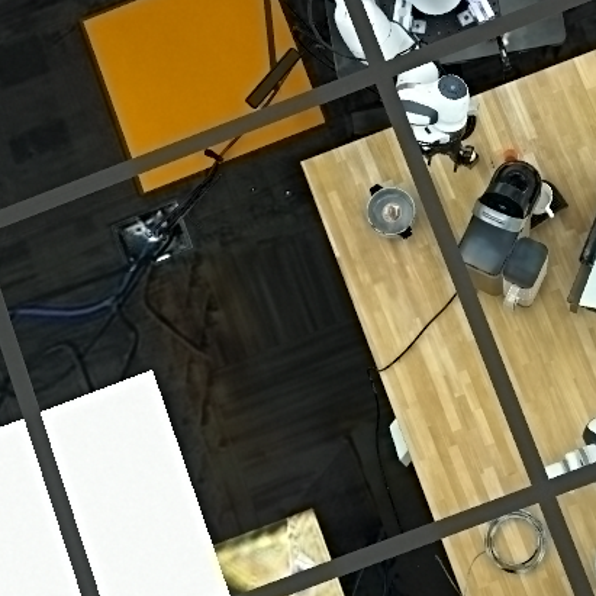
How far does the camera sit from the spot at pixel [52, 363]?
Answer: 5.30 meters
For this image, determine the depth of the spot at pixel [479, 579].
Answer: 4.31 meters
Quick one: depth of the spot at pixel [92, 50]?
Answer: 5.44 meters
